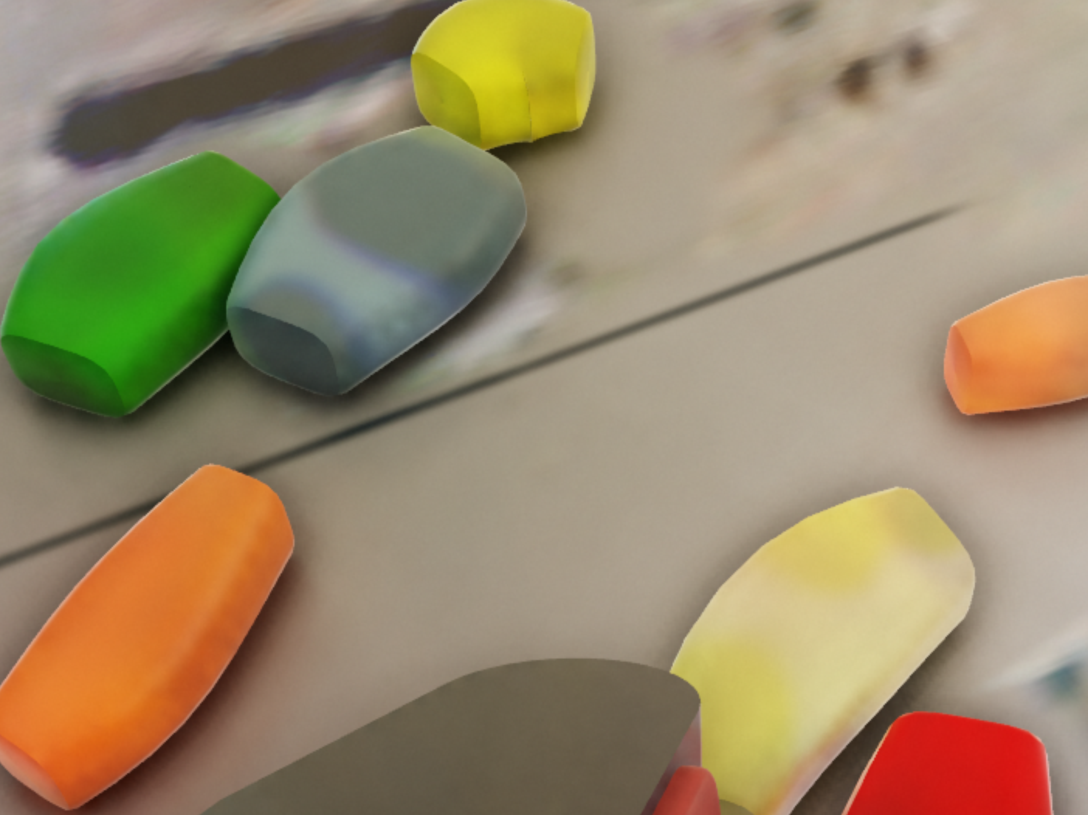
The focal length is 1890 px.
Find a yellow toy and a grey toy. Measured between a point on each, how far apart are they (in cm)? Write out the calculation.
Yellow toy: pixel (837, 626), depth ≈ 21.6 cm
Grey toy: pixel (315, 315), depth ≈ 24.7 cm
Offset across the image ≈ 7.7 cm
Depth offset = 24.7 − 21.6 = 3.1 cm
Straight-line distance = √(offset across the image² + depth offset²) = √(7.7² + 3.1²) = 8.3 cm
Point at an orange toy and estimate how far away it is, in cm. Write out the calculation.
Location: (163, 657)
Edge pixels: (24, 783), (268, 485)
Apparent size = √((268 − 24)² + (783 − 485)²) = 385 px
Real size ≈ 4.4 cm
Depth = focal length × real size / apparent size = 1890 × 4.4 / 385 = 21.6 cm
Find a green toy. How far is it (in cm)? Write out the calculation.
Location: (179, 225)
Edge pixels: (21, 382), (260, 177)
Apparent size = √((260 − 21)² + (382 − 177)²) = 315 px
Real size ≈ 4.3 cm
Depth = focal length × real size / apparent size = 1890 × 4.3 / 315 = 25.8 cm
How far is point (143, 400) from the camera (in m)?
0.25
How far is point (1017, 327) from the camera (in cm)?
24.8
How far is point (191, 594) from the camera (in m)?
0.22
